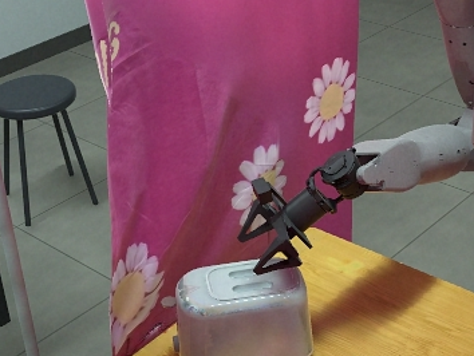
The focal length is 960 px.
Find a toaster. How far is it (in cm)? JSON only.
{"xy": [221, 341], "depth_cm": 164.1}
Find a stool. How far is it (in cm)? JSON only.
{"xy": [26, 102], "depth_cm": 340.5}
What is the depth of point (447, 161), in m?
1.750
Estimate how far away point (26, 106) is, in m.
3.376
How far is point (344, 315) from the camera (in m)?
1.828
